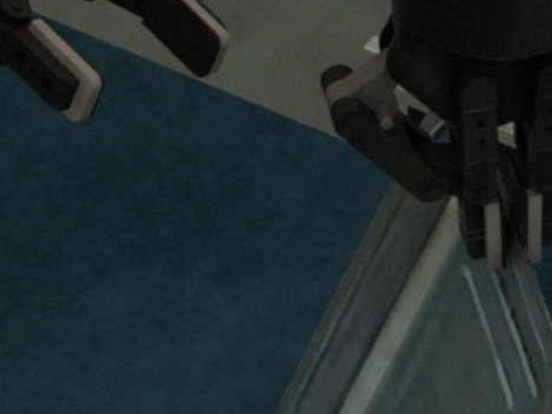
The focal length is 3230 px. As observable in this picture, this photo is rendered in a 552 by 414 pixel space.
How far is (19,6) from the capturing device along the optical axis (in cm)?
121.5

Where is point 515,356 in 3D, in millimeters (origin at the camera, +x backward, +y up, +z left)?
(-1184, -55, -88)

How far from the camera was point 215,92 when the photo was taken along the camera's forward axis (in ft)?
5.271

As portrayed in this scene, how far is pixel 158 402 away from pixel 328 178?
165 mm

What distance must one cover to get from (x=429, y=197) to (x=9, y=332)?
403mm

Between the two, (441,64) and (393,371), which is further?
(393,371)

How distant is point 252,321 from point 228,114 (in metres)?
0.143

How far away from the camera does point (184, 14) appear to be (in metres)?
1.259

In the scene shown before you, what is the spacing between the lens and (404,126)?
3.706 feet

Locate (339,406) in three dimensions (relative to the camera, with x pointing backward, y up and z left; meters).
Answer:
(-1.326, -0.082, -0.026)

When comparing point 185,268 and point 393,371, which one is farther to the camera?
point 185,268

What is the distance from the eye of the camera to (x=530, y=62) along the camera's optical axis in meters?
1.100

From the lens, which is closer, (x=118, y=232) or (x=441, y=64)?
(x=441, y=64)

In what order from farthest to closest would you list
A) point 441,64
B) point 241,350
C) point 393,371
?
point 241,350 → point 393,371 → point 441,64

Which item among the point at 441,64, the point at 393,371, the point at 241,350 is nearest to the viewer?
the point at 441,64

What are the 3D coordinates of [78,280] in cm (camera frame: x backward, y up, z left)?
(-151.4, -3.4, 9.2)

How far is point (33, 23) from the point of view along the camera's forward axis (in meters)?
1.215

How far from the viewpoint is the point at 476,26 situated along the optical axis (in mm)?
1054

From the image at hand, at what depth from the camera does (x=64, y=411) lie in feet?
4.770

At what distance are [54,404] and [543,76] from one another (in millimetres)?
430

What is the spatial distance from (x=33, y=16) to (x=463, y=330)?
489mm

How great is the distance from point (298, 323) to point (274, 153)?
4.57 inches

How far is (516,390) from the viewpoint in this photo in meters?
1.179
